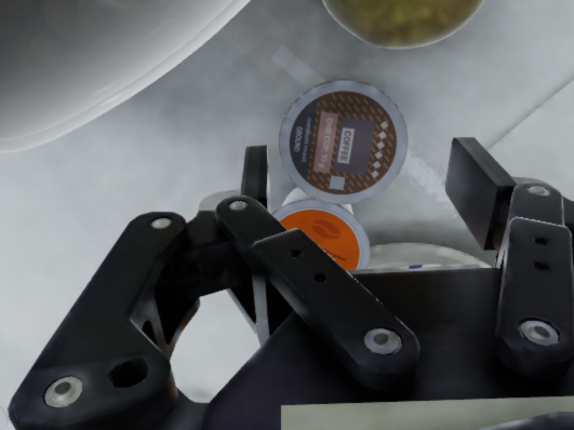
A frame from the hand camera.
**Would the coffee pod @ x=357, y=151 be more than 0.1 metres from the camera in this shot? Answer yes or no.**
yes

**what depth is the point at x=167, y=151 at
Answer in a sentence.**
From the look of it, the point at x=167, y=151 is 0.24 metres from the camera.

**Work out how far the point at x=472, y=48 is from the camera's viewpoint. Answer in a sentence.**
Measured from the camera, the point at x=472, y=48 is 0.21 metres away.

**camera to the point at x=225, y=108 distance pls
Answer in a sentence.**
Relative to the camera, the point at x=225, y=108 sits at a depth of 0.23 metres.

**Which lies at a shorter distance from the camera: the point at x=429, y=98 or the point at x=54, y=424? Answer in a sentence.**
Checking the point at x=429, y=98 against the point at x=54, y=424, the one with less depth is the point at x=54, y=424.

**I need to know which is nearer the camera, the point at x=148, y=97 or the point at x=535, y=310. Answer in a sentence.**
Of the point at x=148, y=97 and the point at x=535, y=310, the shallower in depth is the point at x=535, y=310.

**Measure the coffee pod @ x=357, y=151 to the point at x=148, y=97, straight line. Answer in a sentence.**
The coffee pod @ x=357, y=151 and the point at x=148, y=97 are 0.11 metres apart.

